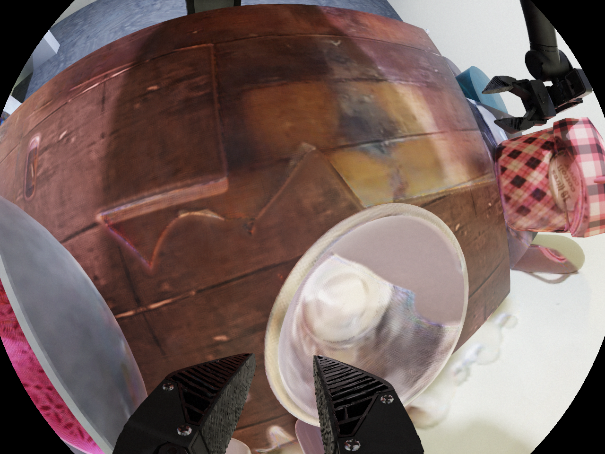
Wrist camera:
[request] What is the depth value of pixel <319, 294>? Don't use digits.
[reply] two hundred five millimetres
[request] delta depth pixel <321, 288> vs pixel <315, 247>? Don't use digits.
[reply] eighty-eight millimetres
[request] Estimate the camera's range to pixel <425, 281>. Don't use digits.
[reply] one hundred eighty-nine millimetres
[request] distance from camera to pixel <351, 301>? Don't use digits.
[reply] two hundred fourteen millimetres
[request] What's the distance from my viewpoint to pixel <306, 389>? Don't use digits.
[reply] one hundred thirty-nine millimetres
[request] Pixel <307, 294> is less than 500 millimetres from camera, true? True or false?
[reply] true
